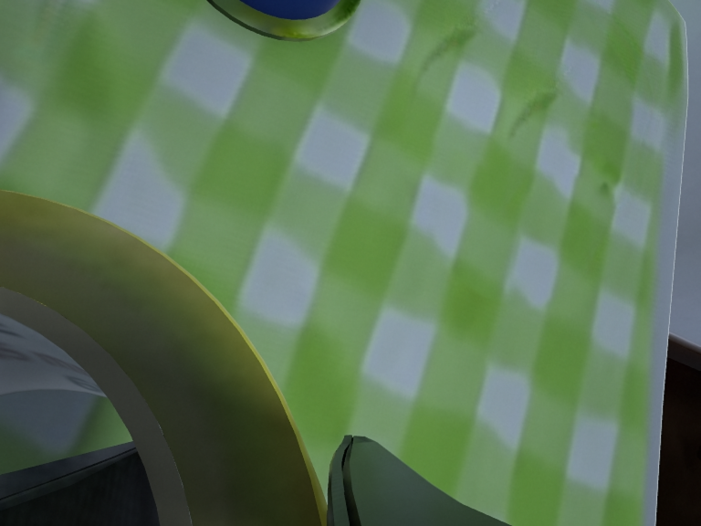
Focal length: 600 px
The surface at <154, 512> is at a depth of 7 cm.
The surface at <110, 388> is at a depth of 7 cm.
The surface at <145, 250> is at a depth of 7 cm.
